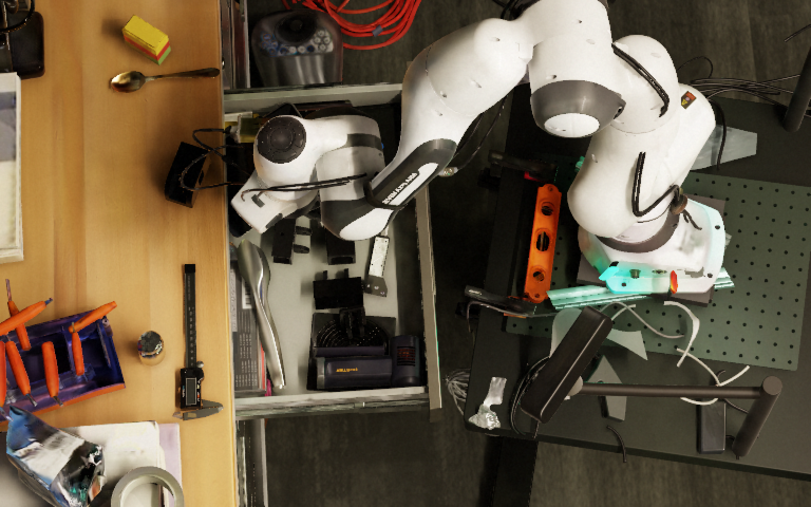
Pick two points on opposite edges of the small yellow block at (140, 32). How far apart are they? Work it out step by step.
Physical size ≈ 6.6 cm
Edge pixels: (126, 23), (163, 46)
Size in pixels = √((163 − 126)² + (46 − 23)²) = 44 px
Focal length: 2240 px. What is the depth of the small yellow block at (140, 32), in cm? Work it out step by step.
Distance from the camera = focal length × physical size / size in pixels = 2240 × 6.6 / 44 = 336.0 cm
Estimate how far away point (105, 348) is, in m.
3.29
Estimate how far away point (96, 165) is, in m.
3.43
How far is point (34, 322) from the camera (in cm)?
335.1
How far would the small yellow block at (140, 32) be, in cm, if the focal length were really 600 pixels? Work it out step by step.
Distance from the camera = focal length × physical size / size in pixels = 600 × 6.6 / 44 = 90.0 cm
